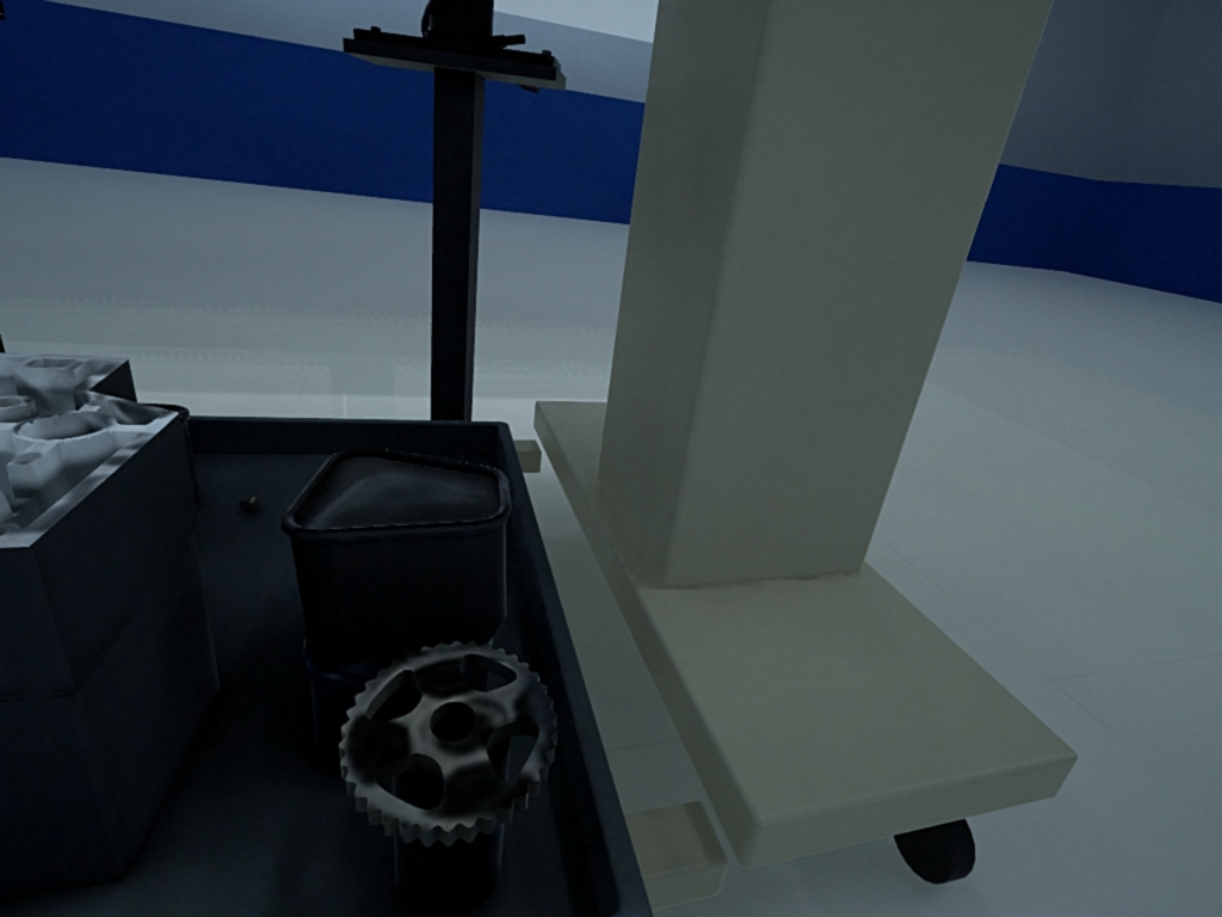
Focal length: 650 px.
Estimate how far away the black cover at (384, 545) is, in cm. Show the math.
True size: about 10.8 cm
Endpoints: (293, 555), (505, 533)
Size in pixels = sqrt((505 - 293)^2 + (555 - 533)^2) = 213 px
Depth = focal length * true size / size in pixels = 650 * 10.8 / 213 = 33.0 cm
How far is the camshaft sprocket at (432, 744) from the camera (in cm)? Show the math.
True size: about 9.1 cm
Endpoints: (339, 749), (557, 738)
Size in pixels = sqrt((557 - 339)^2 + (749 - 738)^2) = 218 px
Depth = focal length * true size / size in pixels = 650 * 9.1 / 218 = 27.1 cm
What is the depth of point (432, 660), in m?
0.318
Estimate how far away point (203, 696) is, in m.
0.387
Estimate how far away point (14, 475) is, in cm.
28.3
